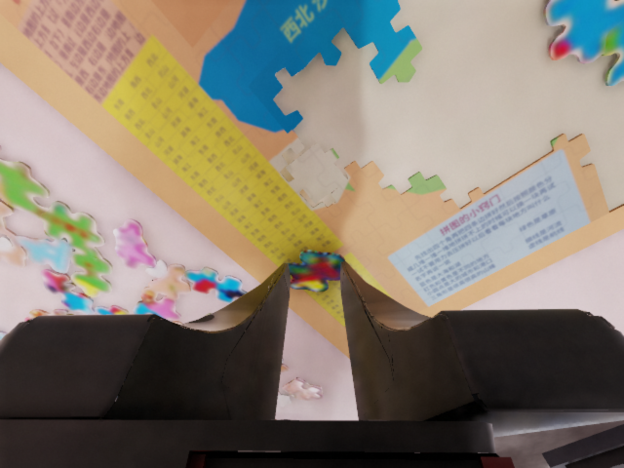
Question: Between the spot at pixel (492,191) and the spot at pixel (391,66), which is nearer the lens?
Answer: the spot at pixel (391,66)

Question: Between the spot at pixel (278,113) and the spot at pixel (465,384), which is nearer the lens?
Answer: the spot at pixel (465,384)

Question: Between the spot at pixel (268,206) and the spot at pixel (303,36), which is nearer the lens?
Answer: the spot at pixel (303,36)

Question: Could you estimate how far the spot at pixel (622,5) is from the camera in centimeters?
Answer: 10.1 cm

